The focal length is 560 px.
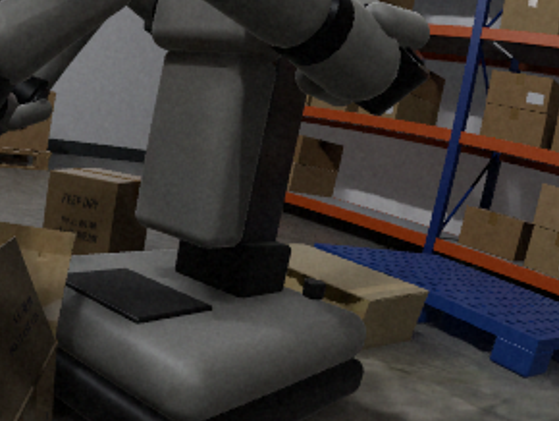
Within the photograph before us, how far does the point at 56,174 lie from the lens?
158.1cm

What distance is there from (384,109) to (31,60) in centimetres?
33.8

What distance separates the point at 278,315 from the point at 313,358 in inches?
3.48

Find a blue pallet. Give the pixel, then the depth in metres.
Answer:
(529,335), 1.432 metres

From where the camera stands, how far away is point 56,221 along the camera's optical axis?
1594 millimetres

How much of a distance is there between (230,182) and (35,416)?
40.9 centimetres

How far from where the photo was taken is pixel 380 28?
39.7 centimetres

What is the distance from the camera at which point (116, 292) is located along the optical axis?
765 millimetres

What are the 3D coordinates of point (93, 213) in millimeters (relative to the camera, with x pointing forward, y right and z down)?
(1574, -538, 0)

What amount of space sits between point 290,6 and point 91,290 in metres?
0.546

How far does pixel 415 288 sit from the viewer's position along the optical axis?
152.6 cm

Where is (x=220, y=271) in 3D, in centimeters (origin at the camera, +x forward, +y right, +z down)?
(91.4, -9.6, 9.9)

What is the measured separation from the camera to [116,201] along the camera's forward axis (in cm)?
156.5

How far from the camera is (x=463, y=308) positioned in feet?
5.295

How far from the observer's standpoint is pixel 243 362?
665mm
